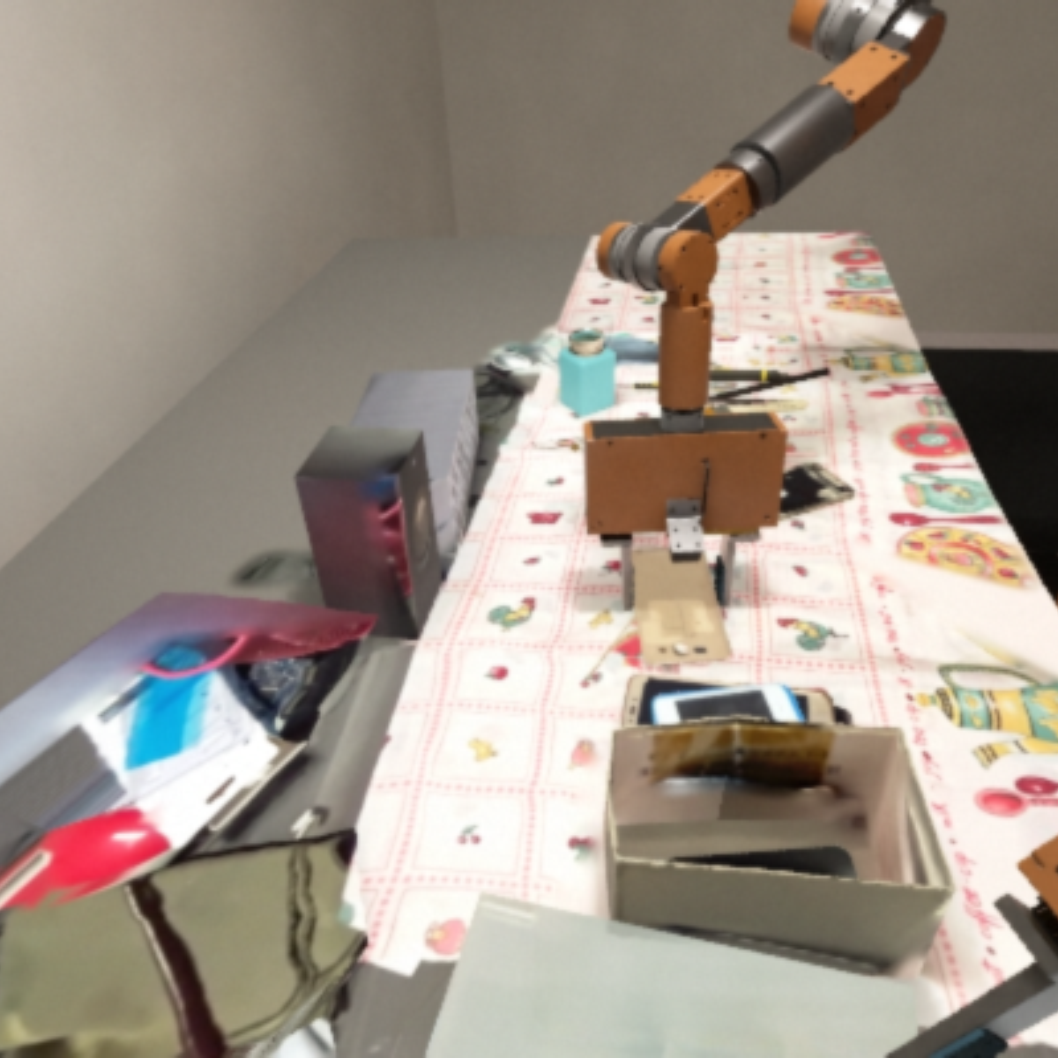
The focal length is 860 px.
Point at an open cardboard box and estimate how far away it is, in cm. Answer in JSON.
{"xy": [683, 763], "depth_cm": 56.2}
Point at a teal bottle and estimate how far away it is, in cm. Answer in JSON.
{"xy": [599, 371], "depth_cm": 104.4}
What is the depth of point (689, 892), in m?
0.48
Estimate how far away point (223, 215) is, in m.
1.57
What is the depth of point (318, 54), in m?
1.90
